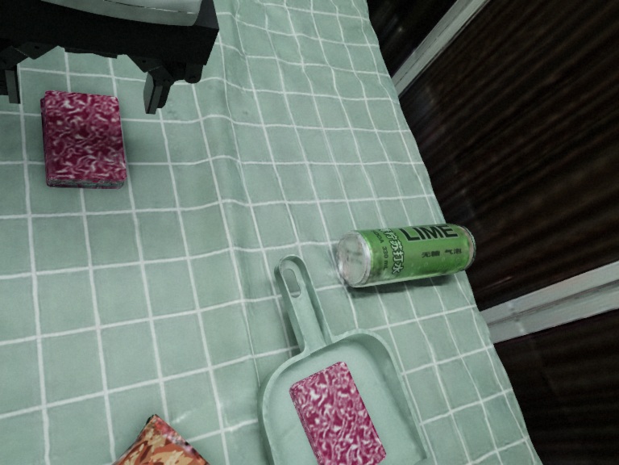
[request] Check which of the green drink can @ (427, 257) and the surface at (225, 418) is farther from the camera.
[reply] green drink can @ (427, 257)
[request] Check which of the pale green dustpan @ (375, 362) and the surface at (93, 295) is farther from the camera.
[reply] pale green dustpan @ (375, 362)
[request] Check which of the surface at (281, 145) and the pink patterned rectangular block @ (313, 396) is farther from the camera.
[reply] surface at (281, 145)
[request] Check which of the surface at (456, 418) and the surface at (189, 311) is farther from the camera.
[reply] surface at (456, 418)
